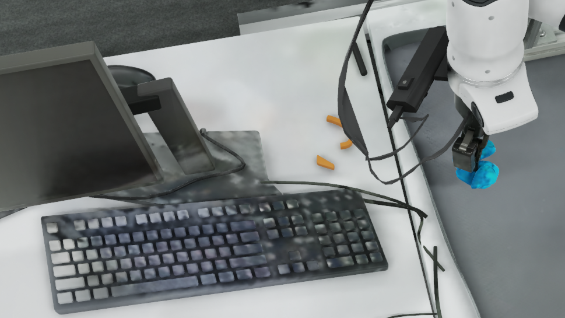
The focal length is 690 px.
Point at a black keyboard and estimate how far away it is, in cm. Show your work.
Position in the image: (195, 259)
Endpoints: (47, 266), (371, 222)
Size in the image = √((371 - 47)² + (266 - 222)²) = 327 px
Actual size ≈ 49.3 cm
Distance = focal length · actual size / size in the image = 690 · 49.3 / 327 = 104.0 cm
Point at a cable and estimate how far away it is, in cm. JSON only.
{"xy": [319, 184], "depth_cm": 105.4}
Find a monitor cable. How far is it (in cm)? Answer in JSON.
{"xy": [203, 129], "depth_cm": 106.8}
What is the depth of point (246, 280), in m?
1.023
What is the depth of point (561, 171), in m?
1.085
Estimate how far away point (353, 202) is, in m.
1.056
